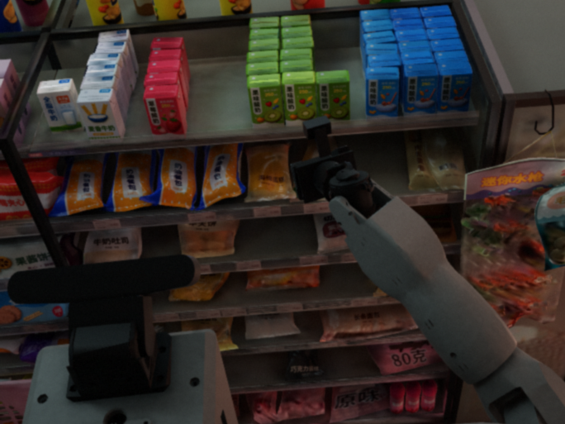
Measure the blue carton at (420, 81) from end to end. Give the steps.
Physical size ≈ 10.4 cm
Endpoints: (419, 114), (421, 64)
Apparent size = sqrt((421 - 419)^2 + (114 - 64)^2) = 50 px
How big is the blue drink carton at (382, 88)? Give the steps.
Physical size ≈ 10.3 cm
Endpoints: (382, 67), (383, 117)
Apparent size = sqrt((383 - 382)^2 + (117 - 67)^2) = 50 px
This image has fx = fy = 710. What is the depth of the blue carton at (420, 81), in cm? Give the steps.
Depth = focal length * physical size / apparent size = 710 * 10.4 / 50 = 147.7 cm
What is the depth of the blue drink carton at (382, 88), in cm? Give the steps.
Depth = focal length * physical size / apparent size = 710 * 10.3 / 50 = 146.3 cm
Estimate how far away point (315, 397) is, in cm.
206.7
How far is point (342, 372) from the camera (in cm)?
200.0
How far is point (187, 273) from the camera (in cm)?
67.4
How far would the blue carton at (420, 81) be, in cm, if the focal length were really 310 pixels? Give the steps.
Depth = focal length * physical size / apparent size = 310 * 10.4 / 50 = 64.5 cm
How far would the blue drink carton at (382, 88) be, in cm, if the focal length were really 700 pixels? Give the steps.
Depth = focal length * physical size / apparent size = 700 * 10.3 / 50 = 144.2 cm
